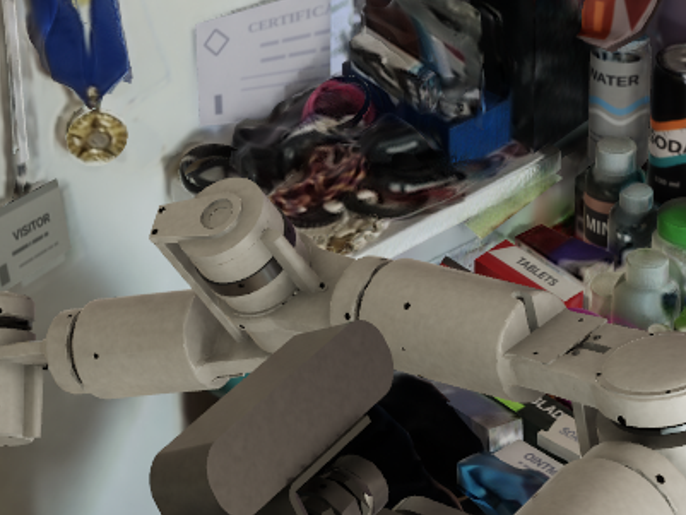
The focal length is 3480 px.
How long would a straight line from the white slab near (x=443, y=216) to the name badge near (x=19, y=224) be? Tell me briefly.
Straight line: 0.38 m.
Depth to the white slab near (x=443, y=216), please. Tell me briefly.
3.12 m.
Tell me the distance from the camera to point (x=413, y=245). Tell me briefly.
3.11 m.
How far is the paper sheet near (x=283, y=60) from the black drink can near (x=683, y=117)? Tell me briefly.
Best guess: 0.37 m.
1 m — is the name badge near (x=19, y=224) closer than that to the camera? Answer yes or no.
No.
